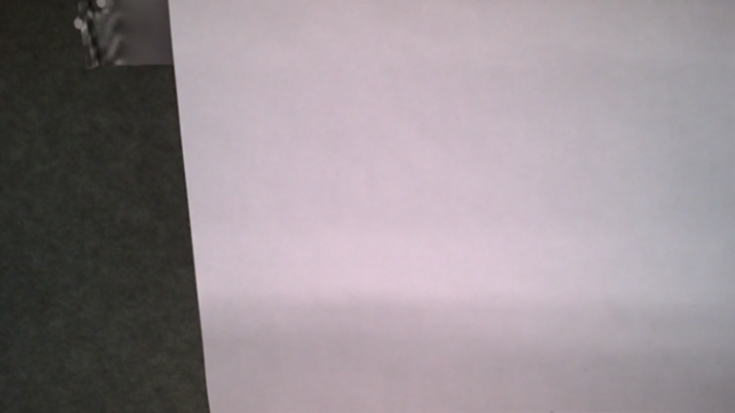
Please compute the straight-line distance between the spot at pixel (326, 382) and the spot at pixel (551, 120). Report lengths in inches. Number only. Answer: 4
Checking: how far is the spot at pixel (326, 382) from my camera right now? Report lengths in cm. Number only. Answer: 28
